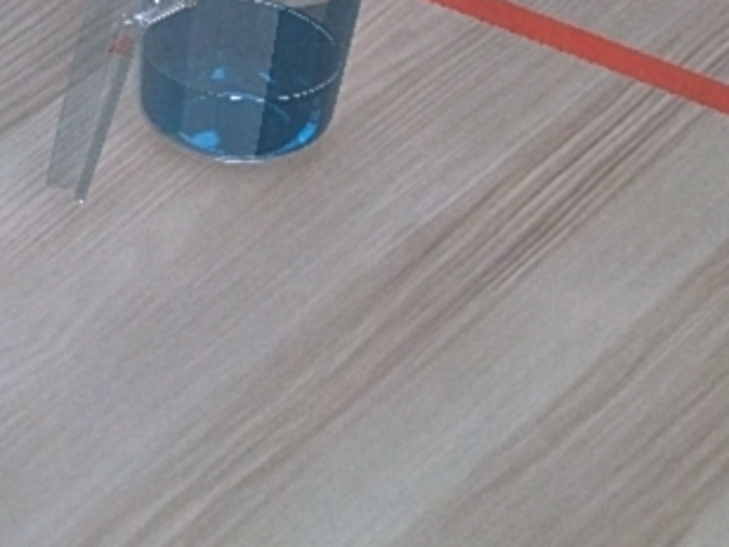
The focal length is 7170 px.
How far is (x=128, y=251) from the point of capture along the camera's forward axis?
2618 millimetres

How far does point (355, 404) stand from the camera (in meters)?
2.55

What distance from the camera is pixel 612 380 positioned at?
2580 mm

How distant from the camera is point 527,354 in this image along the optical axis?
2588mm

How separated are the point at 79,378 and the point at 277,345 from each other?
0.257ft

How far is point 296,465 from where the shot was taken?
251.0cm

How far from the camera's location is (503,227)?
2.66 metres

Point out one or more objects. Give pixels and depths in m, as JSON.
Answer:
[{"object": "blue liquid", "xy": [246, 76], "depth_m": 2.641}]

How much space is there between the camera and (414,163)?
2.69 m

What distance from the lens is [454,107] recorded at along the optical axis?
107.61 inches

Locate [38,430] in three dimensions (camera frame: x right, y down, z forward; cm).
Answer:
(-11.4, 5.5, 251.0)

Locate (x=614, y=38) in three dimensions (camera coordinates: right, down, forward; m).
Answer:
(0.097, -0.091, 2.792)
